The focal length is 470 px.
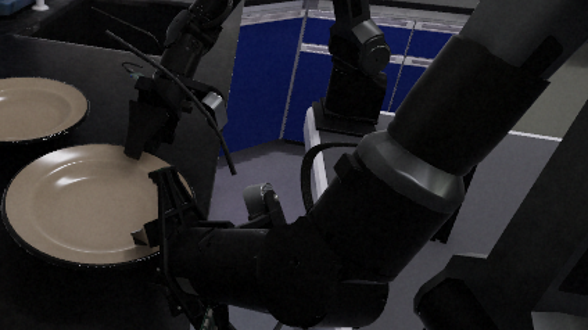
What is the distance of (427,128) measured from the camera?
0.904 feet

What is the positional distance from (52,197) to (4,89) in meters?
0.304

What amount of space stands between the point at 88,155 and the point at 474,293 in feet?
1.458

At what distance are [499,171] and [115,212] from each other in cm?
64.2

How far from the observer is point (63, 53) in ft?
3.241

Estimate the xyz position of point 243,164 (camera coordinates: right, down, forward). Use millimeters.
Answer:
(-249, -4, 2223)

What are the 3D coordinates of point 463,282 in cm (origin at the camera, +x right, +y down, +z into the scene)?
(10.6, 7.7, 41.7)

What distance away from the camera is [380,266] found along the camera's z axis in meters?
0.303

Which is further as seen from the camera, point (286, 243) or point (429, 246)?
point (429, 246)

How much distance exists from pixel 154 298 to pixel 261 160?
1787 mm

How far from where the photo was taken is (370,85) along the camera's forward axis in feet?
3.032

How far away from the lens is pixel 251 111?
6.796 ft

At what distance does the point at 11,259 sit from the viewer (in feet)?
1.597

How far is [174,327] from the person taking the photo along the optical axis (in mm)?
489

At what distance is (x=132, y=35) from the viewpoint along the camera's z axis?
156.7 centimetres
